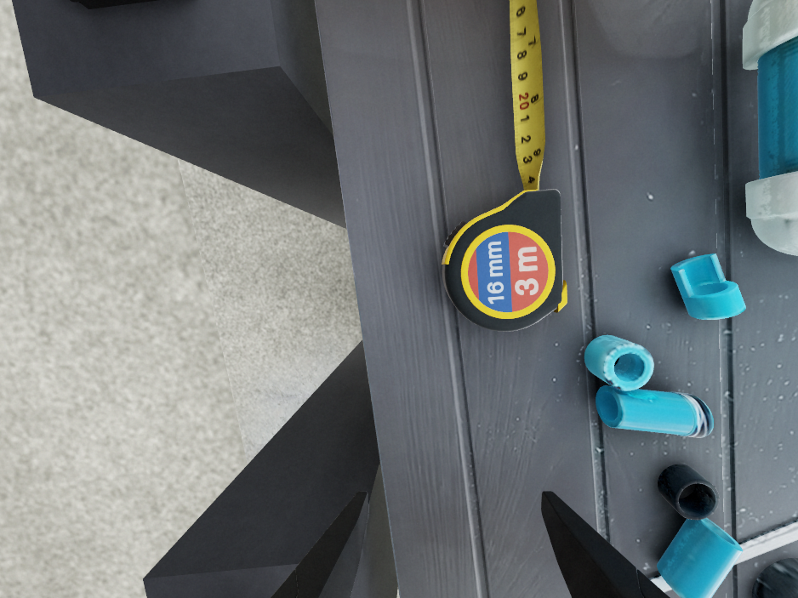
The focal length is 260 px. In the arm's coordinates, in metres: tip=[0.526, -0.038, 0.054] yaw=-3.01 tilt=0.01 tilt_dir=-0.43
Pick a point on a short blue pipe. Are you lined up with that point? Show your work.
Short blue pipe: pixel (692, 561)
Where the gripper would land: (447, 428)
Offset right in the image ≈ 0.137 m
Offset up in the image ≈ -0.069 m
Image right, in the arm's axes = (cos(yaw), sin(yaw)) = (cos(-3.01), sin(-3.01)) = (-0.991, -0.131)
Image up, in the arm's axes = (-sin(yaw), cos(yaw)) = (0.131, -0.991)
Move = offset right × image right + offset up × image up = 0.137 × (-0.991, -0.131) + (-0.069) × (0.131, -0.991) = (-0.145, 0.050) m
Target = tip + move = (0.526, -0.038) + (-0.145, 0.050) = (0.381, 0.012) m
Distance to move = √((-0.145)² + 0.050²) = 0.153 m
Lined up (within 0.02 m)? 0.153 ≥ 0.02, so no
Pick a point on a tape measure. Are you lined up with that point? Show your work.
Tape measure: pixel (512, 254)
Where the gripper would land: (447, 428)
Offset right in the image ≈ 0.027 m
Offset up in the image ≈ 0.103 m
Image right, in the arm's axes = (cos(yaw), sin(yaw)) = (cos(-3.01), sin(-3.01)) = (-0.991, -0.131)
Image up, in the arm's axes = (-sin(yaw), cos(yaw)) = (0.131, -0.991)
Move = offset right × image right + offset up × image up = 0.027 × (-0.991, -0.131) + 0.103 × (0.131, -0.991) = (-0.013, -0.106) m
Target = tip + move = (0.526, -0.038) + (-0.013, -0.106) = (0.513, -0.144) m
Distance to move = √((-0.013)² + (-0.106)²) = 0.107 m
Lined up (within 0.02 m)? 0.107 ≥ 0.02, so no
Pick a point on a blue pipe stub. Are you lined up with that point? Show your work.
Blue pipe stub: pixel (675, 407)
Where the gripper would land: (447, 428)
Offset right in the image ≈ 0.118 m
Offset up in the image ≈ 0.025 m
Image right, in the arm's axes = (cos(yaw), sin(yaw)) = (cos(-3.01), sin(-3.01)) = (-0.991, -0.131)
Image up, in the arm's axes = (-sin(yaw), cos(yaw)) = (0.131, -0.991)
Move = offset right × image right + offset up × image up = 0.118 × (-0.991, -0.131) + 0.025 × (0.131, -0.991) = (-0.114, -0.040) m
Target = tip + move = (0.526, -0.038) + (-0.114, -0.040) = (0.412, -0.078) m
Distance to move = √((-0.114)² + (-0.040)²) = 0.121 m
Lined up (within 0.02 m)? 0.121 ≥ 0.02, so no
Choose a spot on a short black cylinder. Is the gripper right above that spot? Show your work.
Short black cylinder: pixel (700, 508)
Where the gripper would land: (447, 428)
Offset right in the image ≈ 0.148 m
Offset up in the image ≈ -0.044 m
Image right, in the arm's axes = (cos(yaw), sin(yaw)) = (cos(-3.01), sin(-3.01)) = (-0.991, -0.131)
Image up, in the arm's axes = (-sin(yaw), cos(yaw)) = (0.131, -0.991)
Move = offset right × image right + offset up × image up = 0.148 × (-0.991, -0.131) + (-0.044) × (0.131, -0.991) = (-0.152, 0.024) m
Target = tip + move = (0.526, -0.038) + (-0.152, 0.024) = (0.374, -0.014) m
Distance to move = √((-0.152)² + 0.024²) = 0.154 m
Lined up (within 0.02 m)? 0.154 ≥ 0.02, so no
